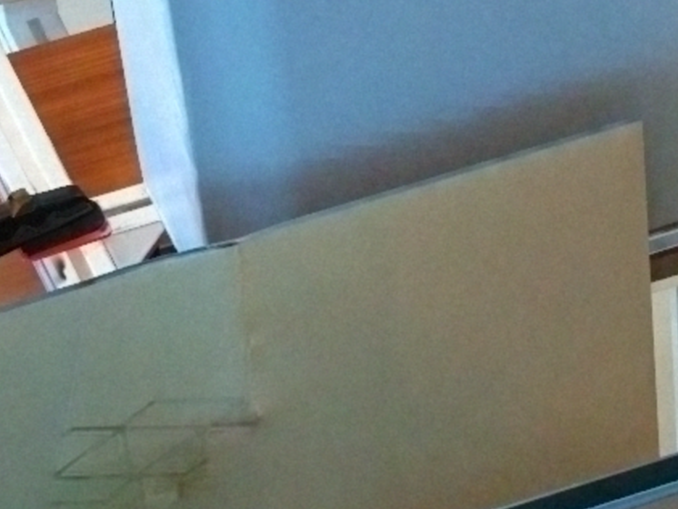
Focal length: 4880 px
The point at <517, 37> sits 2.92 m from the camera.
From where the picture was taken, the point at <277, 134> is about 2.90 m away.
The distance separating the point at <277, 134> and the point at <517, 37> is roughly 0.16 m.
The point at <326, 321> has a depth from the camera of 2.96 m.
